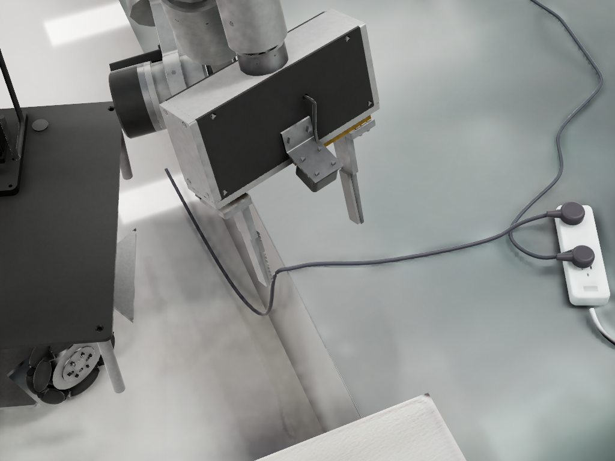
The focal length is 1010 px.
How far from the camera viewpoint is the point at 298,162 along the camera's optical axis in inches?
29.53

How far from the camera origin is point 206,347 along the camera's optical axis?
186.8cm

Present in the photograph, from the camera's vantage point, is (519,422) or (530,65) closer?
(519,422)

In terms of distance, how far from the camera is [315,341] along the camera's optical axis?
1573mm

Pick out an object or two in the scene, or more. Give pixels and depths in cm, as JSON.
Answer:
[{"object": "white power strip", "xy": [587, 275], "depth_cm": 156.2}]

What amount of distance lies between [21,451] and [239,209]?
1155mm

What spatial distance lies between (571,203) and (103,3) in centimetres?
134.9

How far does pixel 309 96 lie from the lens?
2.452ft

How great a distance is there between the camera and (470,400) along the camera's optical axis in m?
1.462

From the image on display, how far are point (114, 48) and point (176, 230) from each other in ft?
1.873

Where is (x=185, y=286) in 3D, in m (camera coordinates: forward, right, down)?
(1.952, -0.235, 0.107)

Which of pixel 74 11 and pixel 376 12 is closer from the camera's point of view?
pixel 376 12

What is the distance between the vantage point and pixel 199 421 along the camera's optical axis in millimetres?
1776

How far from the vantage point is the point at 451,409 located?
145.4 cm

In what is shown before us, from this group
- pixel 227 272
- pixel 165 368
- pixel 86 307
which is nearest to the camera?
pixel 86 307

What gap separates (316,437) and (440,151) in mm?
889

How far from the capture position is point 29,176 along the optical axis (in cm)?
170.5

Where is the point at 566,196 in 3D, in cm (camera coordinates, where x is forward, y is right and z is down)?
(169.1, 43.4, -5.7)
